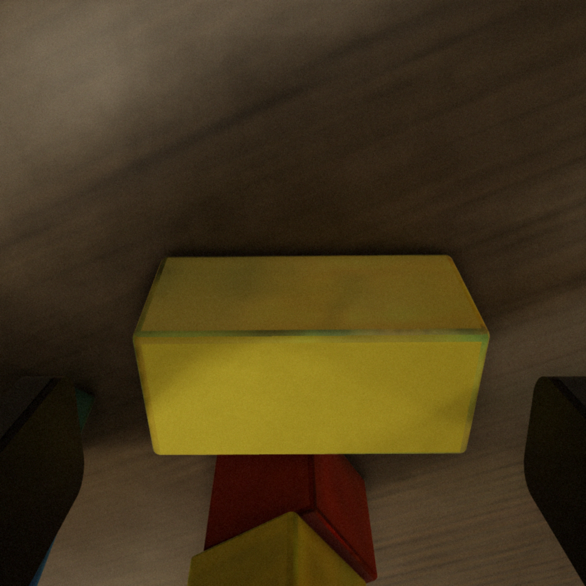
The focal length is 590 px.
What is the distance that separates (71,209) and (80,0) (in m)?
0.039

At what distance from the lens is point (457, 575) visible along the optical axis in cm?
18.5

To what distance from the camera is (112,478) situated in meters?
0.161

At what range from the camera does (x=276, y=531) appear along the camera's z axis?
12.1 centimetres

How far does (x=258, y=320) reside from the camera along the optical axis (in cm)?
10.3

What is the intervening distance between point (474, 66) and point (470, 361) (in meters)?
0.052

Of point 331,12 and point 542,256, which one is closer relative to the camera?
point 331,12

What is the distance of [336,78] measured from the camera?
10.6 cm

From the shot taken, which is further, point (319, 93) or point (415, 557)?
point (415, 557)

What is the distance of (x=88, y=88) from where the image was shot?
107 mm

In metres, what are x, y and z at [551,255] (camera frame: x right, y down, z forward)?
(0.055, -0.008, 0.125)

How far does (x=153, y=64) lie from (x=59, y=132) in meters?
0.023

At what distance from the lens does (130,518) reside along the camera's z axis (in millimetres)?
170

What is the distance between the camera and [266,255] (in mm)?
125

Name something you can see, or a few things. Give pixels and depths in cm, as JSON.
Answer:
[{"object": "yellow bar", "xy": [271, 387], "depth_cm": 10.6}]

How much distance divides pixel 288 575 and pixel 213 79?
0.304ft

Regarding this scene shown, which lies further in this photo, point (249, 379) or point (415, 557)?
point (415, 557)

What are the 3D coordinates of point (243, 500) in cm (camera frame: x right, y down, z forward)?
(-1.1, 4.8, 13.7)
